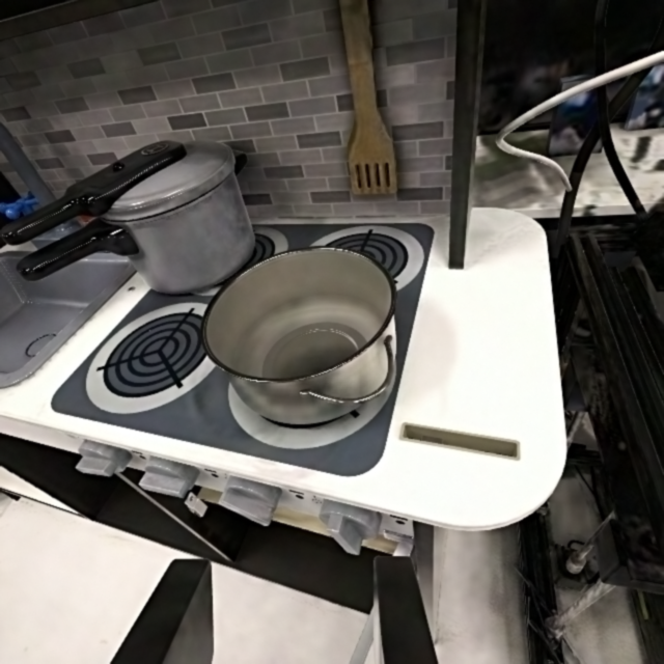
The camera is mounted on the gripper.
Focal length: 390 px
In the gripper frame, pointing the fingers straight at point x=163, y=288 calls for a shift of 0.15 m left and 0.07 m up.
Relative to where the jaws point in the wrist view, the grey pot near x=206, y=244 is 0.11 m up.
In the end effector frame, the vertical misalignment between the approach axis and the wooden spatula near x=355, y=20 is 0.26 m up.
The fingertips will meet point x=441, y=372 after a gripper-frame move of 0.08 m right, 0.02 m up and 0.17 m forward.
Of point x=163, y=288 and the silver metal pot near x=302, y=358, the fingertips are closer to the silver metal pot near x=302, y=358.
